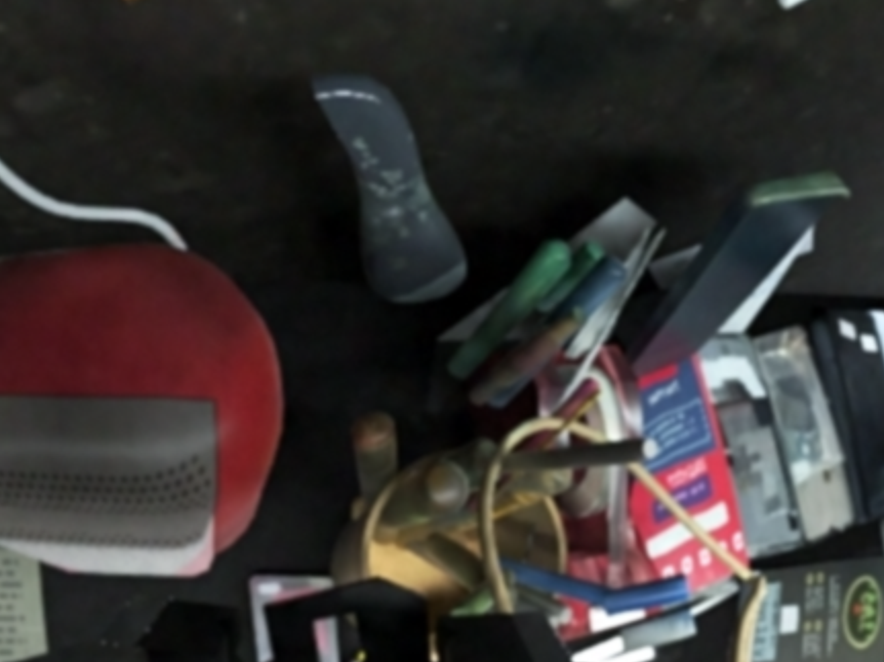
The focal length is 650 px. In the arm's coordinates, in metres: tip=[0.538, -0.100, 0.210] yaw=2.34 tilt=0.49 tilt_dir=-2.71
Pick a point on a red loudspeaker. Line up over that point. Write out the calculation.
Red loudspeaker: at (146, 392)
Spot straight below the gripper: (261, 614)
Gap right in the picture ≈ -0.045 m
Gap up in the picture ≈ 0.062 m
Picture right, in the arm's axes = (cos(yaw), sin(yaw)) = (cos(2.34), sin(2.34)) = (-0.696, 0.718)
Picture up, in the arm's axes = (-sin(yaw), cos(yaw)) = (-0.718, -0.696)
Move = gap right · picture right + gap up · picture up = -0.045 · (-0.696, 0.718) + 0.062 · (-0.718, -0.696) = (-0.013, -0.075) m
Goal = tip + move = (0.538, -0.100) + (-0.013, -0.075) = (0.525, -0.175) m
Length of the move = √((-0.013)² + (-0.075)²) = 0.076 m
Lined up before the move (within 0.02 m)? 0.076 ≥ 0.02, so no
